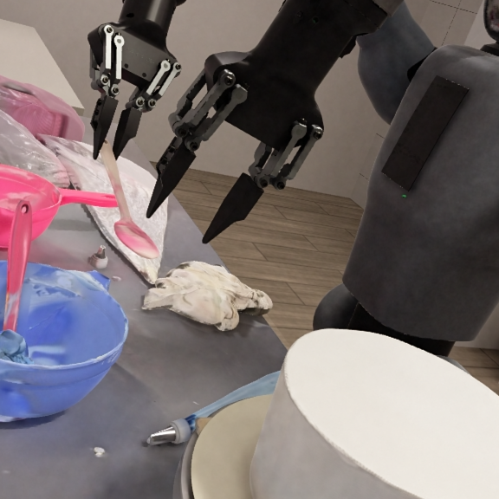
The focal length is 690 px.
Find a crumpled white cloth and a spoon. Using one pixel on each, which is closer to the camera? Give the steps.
Crumpled white cloth: at (212, 290), depth: about 100.8 cm
Spoon: at (142, 245), depth: about 52.6 cm
Compare the depths: 52.6 < 100.8
Answer: spoon
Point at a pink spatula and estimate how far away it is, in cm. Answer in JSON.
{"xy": [5, 342], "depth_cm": 69.0}
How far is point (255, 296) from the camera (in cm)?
103.1
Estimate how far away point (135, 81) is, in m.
0.67
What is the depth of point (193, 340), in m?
0.93
